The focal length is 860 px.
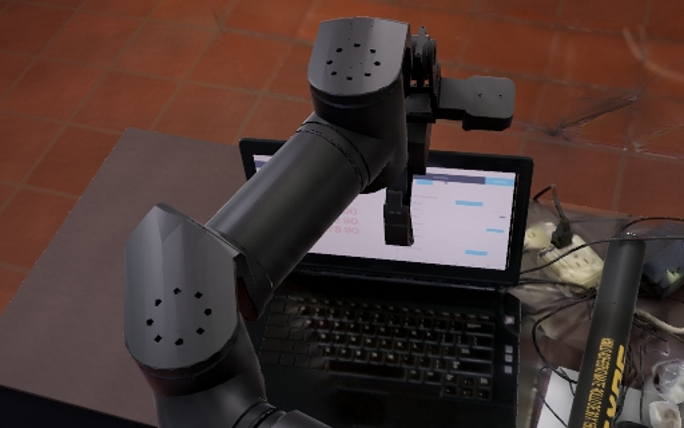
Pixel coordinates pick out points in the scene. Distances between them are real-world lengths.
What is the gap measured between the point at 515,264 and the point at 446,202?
0.452ft

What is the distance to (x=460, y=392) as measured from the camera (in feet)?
3.430

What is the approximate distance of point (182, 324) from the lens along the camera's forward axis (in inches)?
21.95

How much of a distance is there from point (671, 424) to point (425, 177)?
40.8 cm

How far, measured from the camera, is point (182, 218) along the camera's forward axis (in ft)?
2.005

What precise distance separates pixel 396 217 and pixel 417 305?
0.945 feet

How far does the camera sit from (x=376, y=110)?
26.98 inches

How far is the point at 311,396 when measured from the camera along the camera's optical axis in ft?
3.475

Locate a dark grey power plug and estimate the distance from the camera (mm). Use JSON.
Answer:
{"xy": [565, 233], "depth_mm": 1163}

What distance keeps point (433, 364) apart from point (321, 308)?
17.0cm

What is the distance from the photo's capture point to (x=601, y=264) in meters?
1.158

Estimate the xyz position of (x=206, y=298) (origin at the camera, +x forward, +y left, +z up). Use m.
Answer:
(0.569, 0.090, -0.056)

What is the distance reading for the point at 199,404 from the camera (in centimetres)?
56.2

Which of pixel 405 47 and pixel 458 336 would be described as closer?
pixel 405 47

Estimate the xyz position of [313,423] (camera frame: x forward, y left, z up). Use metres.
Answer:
(0.558, 0.019, -0.136)

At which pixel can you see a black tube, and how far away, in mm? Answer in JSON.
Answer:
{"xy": [597, 413], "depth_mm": 987}

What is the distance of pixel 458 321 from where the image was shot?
111.3cm

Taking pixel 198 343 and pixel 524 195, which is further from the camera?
pixel 524 195

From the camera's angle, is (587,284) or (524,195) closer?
(524,195)
